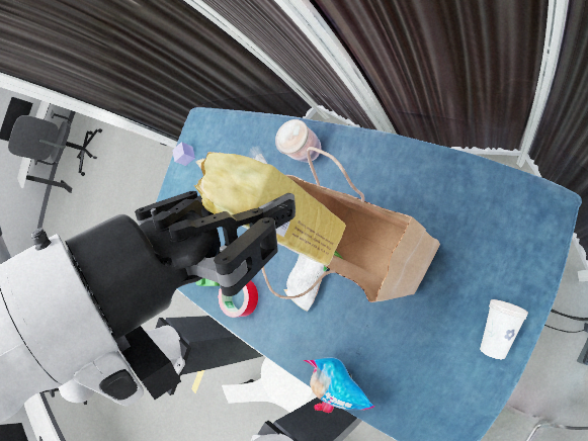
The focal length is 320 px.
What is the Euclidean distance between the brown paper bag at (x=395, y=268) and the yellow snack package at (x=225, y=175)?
It's about 0.246 meters.

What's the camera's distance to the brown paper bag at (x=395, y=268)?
0.378 meters or so.

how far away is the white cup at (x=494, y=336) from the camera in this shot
Maybe 0.438 meters.

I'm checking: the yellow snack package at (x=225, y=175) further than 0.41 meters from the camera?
No.

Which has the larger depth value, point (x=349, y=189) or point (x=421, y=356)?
Point (x=349, y=189) is farther.

